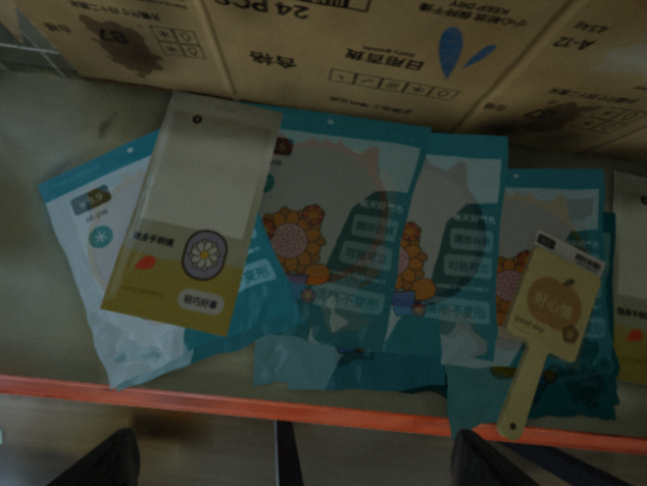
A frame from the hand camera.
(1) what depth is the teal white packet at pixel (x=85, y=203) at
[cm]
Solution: 33.6 cm
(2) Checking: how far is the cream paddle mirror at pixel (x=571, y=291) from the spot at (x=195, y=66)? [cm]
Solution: 41.6 cm
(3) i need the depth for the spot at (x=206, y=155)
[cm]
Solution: 35.4 cm
